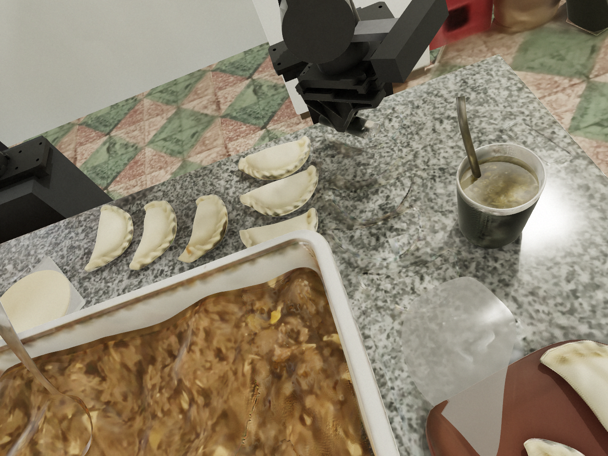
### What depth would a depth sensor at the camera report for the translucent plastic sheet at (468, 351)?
It's 15.5 inches away.

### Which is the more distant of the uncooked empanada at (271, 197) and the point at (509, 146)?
That would be the uncooked empanada at (271, 197).

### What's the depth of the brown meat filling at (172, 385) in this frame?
About 16.9 inches.

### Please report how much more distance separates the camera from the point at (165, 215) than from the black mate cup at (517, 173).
Approximately 6.6 inches.

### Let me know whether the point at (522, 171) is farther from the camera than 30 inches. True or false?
false

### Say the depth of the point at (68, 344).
Approximately 17.9 inches.

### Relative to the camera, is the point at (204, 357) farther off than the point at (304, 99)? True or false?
false

